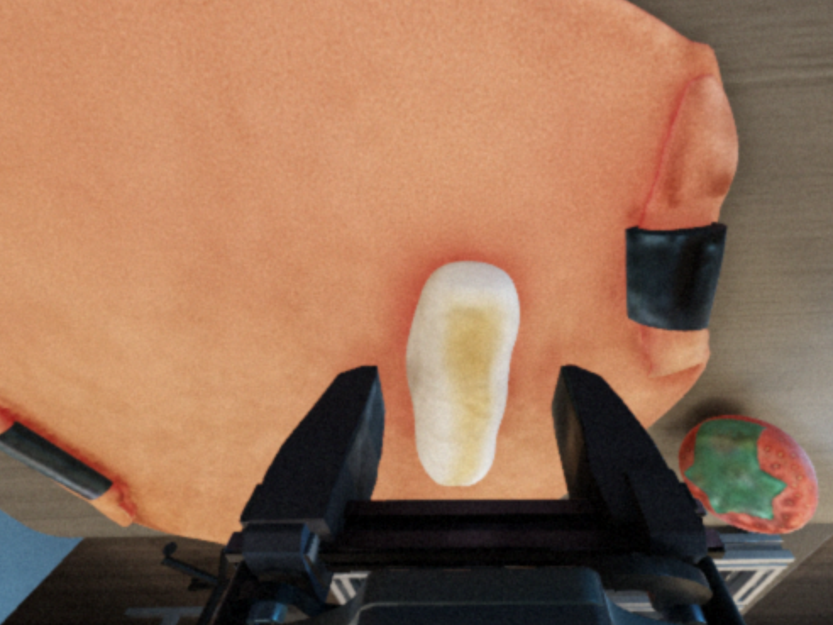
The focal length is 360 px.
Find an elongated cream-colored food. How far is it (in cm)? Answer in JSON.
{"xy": [466, 344], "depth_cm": 10.0}
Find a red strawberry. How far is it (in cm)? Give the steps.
Position in the image: (764, 486)
Endpoints: (748, 417), (748, 531)
Size in pixels = 531 − 417 = 114 px
True size ≈ 4.1 cm
Distance from the camera = focal length × true size / size in pixels = 360 × 4.1 / 114 = 12.9 cm
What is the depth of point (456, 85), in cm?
8.3
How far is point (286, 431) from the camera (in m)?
0.155
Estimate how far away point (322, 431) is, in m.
0.084
